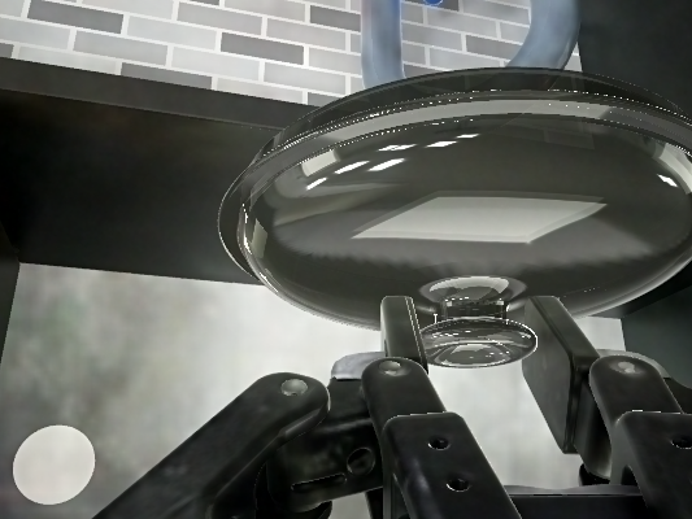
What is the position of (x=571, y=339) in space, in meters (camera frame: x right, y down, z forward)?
(0.046, 0.016, 0.141)

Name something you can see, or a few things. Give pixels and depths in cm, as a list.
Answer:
- dark grey lid (487, 213): 12.9 cm

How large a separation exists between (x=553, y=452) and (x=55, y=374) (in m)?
0.216

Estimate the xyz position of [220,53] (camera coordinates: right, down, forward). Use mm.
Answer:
(-63, -103, 340)

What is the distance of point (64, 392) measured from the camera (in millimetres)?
263

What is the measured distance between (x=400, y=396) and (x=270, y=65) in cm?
26.5

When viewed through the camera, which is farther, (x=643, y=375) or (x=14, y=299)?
(x=14, y=299)

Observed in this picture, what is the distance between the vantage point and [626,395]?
11.4 centimetres

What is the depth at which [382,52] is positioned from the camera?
27.9 centimetres

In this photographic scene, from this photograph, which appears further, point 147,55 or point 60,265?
point 147,55

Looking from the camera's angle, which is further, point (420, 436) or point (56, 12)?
point (56, 12)

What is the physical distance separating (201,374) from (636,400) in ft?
0.655

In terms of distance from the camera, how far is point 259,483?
12.6 cm

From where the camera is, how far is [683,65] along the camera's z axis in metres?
0.321

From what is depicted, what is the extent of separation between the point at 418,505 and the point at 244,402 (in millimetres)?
41

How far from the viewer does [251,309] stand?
29.6 cm

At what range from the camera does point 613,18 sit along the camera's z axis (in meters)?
0.378

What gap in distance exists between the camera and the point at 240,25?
35.0 cm
